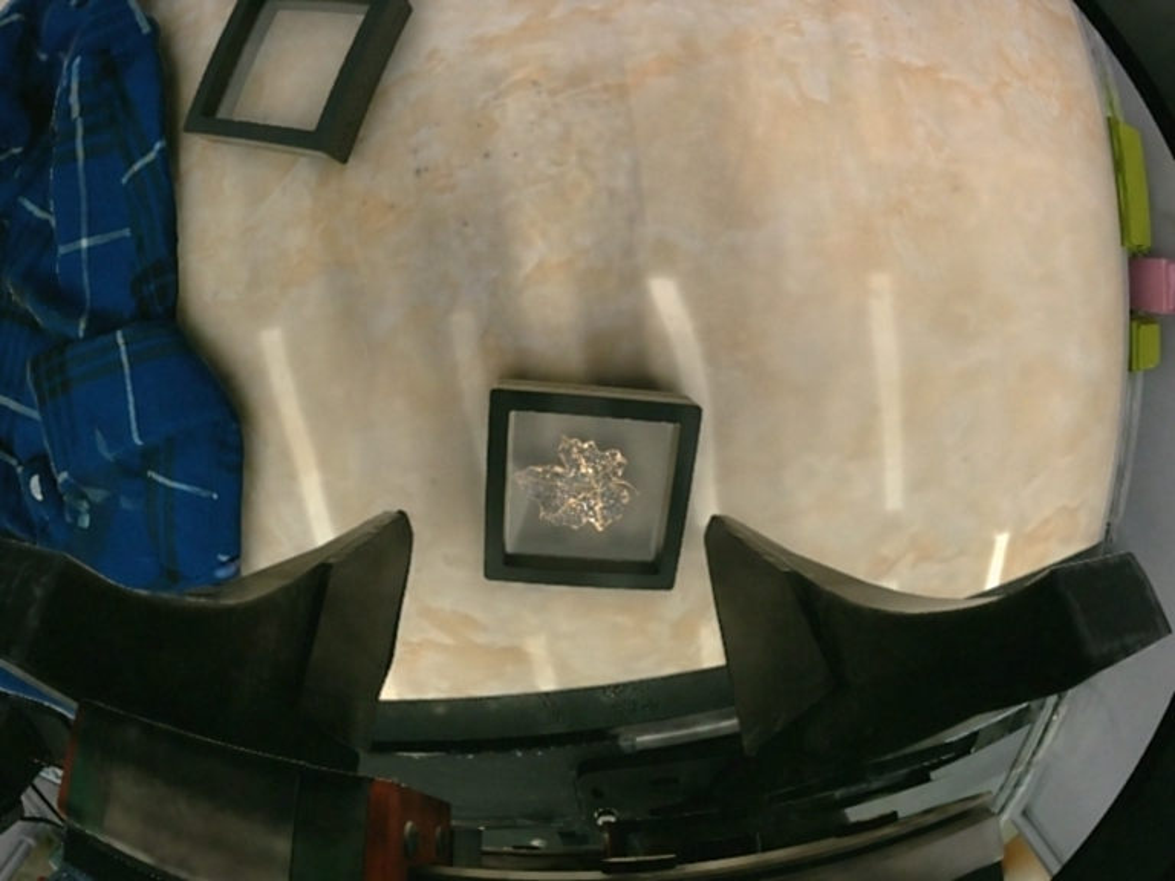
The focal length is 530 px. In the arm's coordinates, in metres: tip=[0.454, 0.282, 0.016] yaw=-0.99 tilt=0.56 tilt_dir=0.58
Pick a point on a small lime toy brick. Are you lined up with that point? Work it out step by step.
Small lime toy brick: pixel (1148, 335)
Going straight down, the gripper lands at: (558, 466)
Error right in the image ~ 0.346 m
Error up in the image ~ 0.077 m
Image right, in the arm's axes = (cos(yaw), sin(yaw)) = (cos(-0.99), sin(-0.99)) = (0.549, -0.836)
Image up, in the arm's axes = (-sin(yaw), cos(yaw)) = (0.836, 0.549)
Move = error right * image right + error up * image up = 0.346 * (0.549, -0.836) + 0.077 * (0.836, 0.549) = (0.254, -0.247) m
Goal = tip + move = (0.454, 0.282) + (0.254, -0.247) = (0.708, 0.035) m
Length of the move = sqrt(0.254**2 + (-0.247)**2) = 0.354 m
Lined up (within 0.02 m)? 0.354 >= 0.02, so no
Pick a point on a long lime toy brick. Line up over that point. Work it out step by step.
Long lime toy brick: pixel (1139, 219)
Going straight down, the gripper lands at: (558, 466)
Error right in the image ~ 0.328 m
Error up in the image ~ 0.145 m
Image right, in the arm's axes = (cos(yaw), sin(yaw)) = (cos(-0.99), sin(-0.99)) = (0.549, -0.836)
Image up, in the arm's axes = (-sin(yaw), cos(yaw)) = (0.836, 0.549)
Move = error right * image right + error up * image up = 0.328 * (0.549, -0.836) + 0.145 * (0.836, 0.549) = (0.301, -0.195) m
Goal = tip + move = (0.454, 0.282) + (0.301, -0.195) = (0.755, 0.087) m
Length of the move = sqrt(0.301**2 + (-0.195)**2) = 0.359 m
Lined up to begin with (within 0.02 m)? 0.359 >= 0.02, so no
